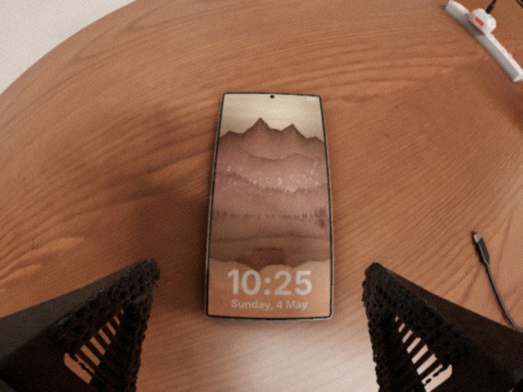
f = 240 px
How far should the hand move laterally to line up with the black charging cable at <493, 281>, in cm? right: 20.9
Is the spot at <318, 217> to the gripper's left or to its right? right
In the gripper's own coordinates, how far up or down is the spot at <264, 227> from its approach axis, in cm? down: 1.0
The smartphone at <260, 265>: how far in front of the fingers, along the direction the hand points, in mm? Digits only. 35
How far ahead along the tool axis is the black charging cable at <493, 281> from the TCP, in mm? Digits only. 19
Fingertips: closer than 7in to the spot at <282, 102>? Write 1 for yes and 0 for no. 1
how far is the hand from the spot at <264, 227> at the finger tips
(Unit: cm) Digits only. 5.2
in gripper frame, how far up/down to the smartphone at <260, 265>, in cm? down: 2.7
